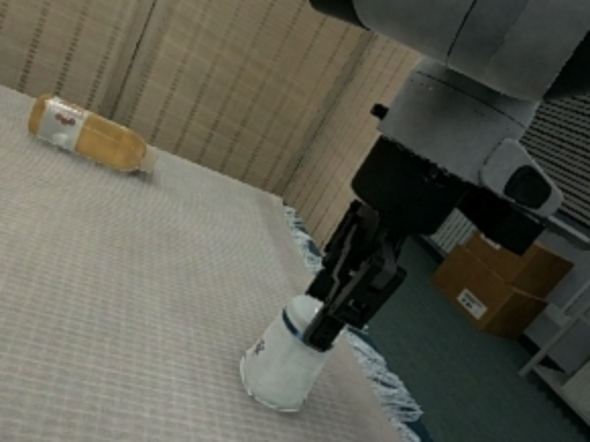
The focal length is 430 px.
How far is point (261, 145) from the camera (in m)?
1.108
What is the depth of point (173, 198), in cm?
65.5
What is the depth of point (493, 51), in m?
0.198
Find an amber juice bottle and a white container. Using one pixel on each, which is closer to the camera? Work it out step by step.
Amber juice bottle: pixel (51, 117), depth ≈ 59.1 cm
White container: pixel (293, 367), depth ≈ 36.4 cm
Compare the depths: 36.4 < 59.1
Answer: white container
